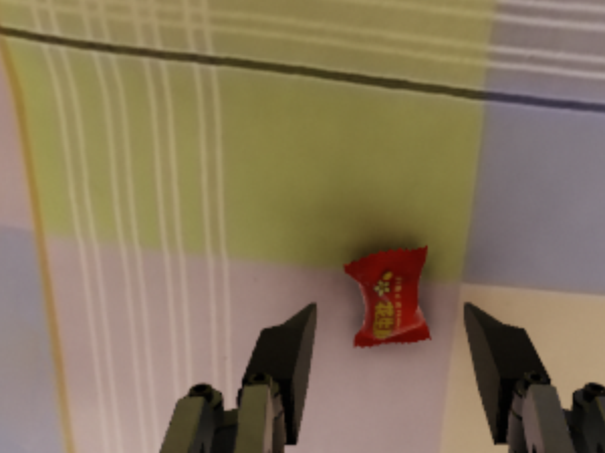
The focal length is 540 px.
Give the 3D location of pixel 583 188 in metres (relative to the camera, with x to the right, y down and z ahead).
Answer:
(0.105, -0.014, 0.190)

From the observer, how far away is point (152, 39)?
0.196m

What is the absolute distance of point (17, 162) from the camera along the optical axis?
21.9 centimetres

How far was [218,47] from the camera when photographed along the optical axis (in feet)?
0.637

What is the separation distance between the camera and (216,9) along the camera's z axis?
0.190 meters

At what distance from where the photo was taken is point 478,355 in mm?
155

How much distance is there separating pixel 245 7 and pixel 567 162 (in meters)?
0.125

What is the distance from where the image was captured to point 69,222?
0.222m

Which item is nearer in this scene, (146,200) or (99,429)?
(146,200)

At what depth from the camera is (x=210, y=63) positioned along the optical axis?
0.197 meters

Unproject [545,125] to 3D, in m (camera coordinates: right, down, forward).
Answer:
(0.088, -0.036, 0.187)

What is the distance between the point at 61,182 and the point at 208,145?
0.058m

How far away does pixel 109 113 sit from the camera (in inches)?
8.21

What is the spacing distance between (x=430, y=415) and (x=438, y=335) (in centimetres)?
4.0

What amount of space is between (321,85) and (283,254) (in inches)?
2.57

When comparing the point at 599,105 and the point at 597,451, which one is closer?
the point at 597,451

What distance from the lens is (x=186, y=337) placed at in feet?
0.757

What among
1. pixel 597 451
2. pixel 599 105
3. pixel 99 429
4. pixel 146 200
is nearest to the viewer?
pixel 597 451

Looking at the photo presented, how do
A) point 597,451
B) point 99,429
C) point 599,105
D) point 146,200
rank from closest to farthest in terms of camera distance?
point 597,451
point 599,105
point 146,200
point 99,429

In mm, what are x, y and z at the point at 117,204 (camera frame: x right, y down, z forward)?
(-68, -8, 217)

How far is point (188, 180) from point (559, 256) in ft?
0.474

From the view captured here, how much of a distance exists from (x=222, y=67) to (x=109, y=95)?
0.042m
